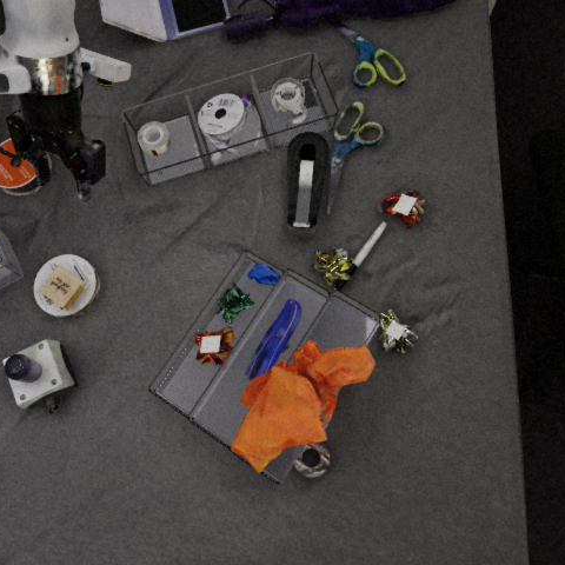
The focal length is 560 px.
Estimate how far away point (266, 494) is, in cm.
78.3
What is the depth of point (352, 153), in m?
0.93
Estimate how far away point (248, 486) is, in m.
0.79
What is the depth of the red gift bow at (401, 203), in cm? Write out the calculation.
Real span ≈ 5.6 cm
Edge pixels: (388, 195), (420, 214)
Span in pixels = √((420 - 388)² + (214 - 195)²) = 37 px
Depth = focal length × real span / span in pixels = 560 × 5.6 / 37 = 84.8 cm
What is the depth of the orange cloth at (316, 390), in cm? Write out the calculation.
Real span ≈ 21.2 cm
Edge pixels: (231, 449), (370, 353)
Span in pixels = √((370 - 231)² + (449 - 353)²) = 169 px
Depth = focal length × real span / span in pixels = 560 × 21.2 / 169 = 70.2 cm
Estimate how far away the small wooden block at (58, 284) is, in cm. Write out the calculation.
Real span ≈ 5.5 cm
Edge pixels: (48, 277), (77, 298)
Span in pixels = √((77 - 48)² + (298 - 277)²) = 36 px
Depth = focal length × real span / span in pixels = 560 × 5.5 / 36 = 85.6 cm
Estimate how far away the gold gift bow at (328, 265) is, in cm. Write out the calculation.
Real span ≈ 5.9 cm
Edge pixels: (316, 269), (352, 260)
Span in pixels = √((352 - 316)² + (269 - 260)²) = 37 px
Depth = focal length × real span / span in pixels = 560 × 5.9 / 37 = 89.3 cm
